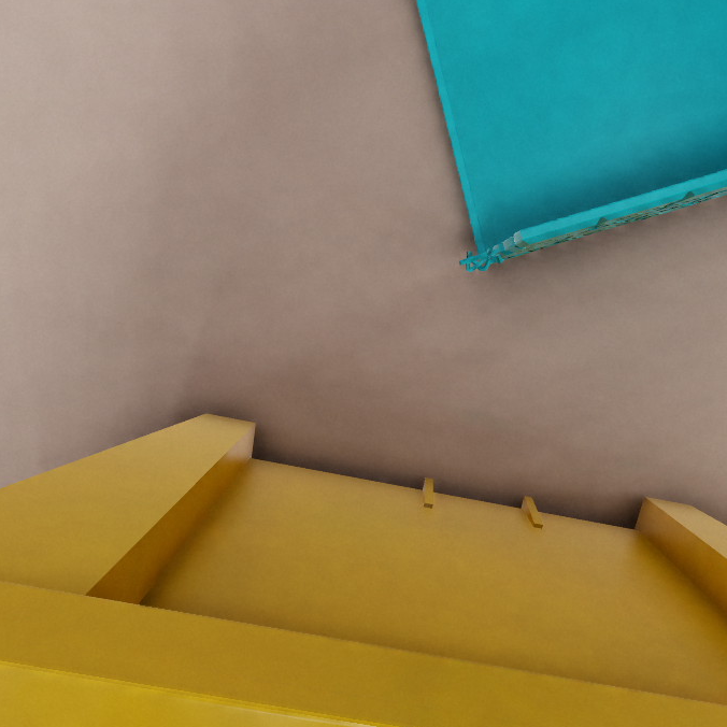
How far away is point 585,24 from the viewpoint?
0.294ft

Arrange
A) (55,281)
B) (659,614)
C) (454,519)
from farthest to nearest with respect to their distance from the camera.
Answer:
1. (55,281)
2. (454,519)
3. (659,614)

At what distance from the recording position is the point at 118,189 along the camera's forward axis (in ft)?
0.341

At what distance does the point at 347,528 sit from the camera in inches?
3.01

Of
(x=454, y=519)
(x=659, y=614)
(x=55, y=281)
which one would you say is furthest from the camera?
(x=55, y=281)

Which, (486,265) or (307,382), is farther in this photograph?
(307,382)

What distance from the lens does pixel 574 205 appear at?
0.092m

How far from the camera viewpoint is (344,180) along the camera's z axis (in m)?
0.099

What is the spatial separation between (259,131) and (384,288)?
3.4 centimetres

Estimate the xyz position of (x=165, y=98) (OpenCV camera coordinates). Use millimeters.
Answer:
(-33, -44, 101)

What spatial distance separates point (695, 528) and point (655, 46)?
80 mm

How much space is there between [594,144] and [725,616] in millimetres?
78

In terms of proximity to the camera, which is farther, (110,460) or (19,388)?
(19,388)

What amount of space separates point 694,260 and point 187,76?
0.094 metres

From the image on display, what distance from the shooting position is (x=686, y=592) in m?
0.070

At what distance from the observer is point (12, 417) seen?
11.1 centimetres

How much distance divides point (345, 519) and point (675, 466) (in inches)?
2.64

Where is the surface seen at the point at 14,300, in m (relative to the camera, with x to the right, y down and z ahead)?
(-0.064, -0.010, 0.109)

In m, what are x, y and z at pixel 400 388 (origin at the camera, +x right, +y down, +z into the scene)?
(0.008, 0.005, 0.102)

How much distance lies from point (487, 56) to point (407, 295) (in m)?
0.040

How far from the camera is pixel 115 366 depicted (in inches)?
4.24

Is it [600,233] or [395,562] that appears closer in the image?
[395,562]

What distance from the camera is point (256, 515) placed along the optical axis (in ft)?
0.250
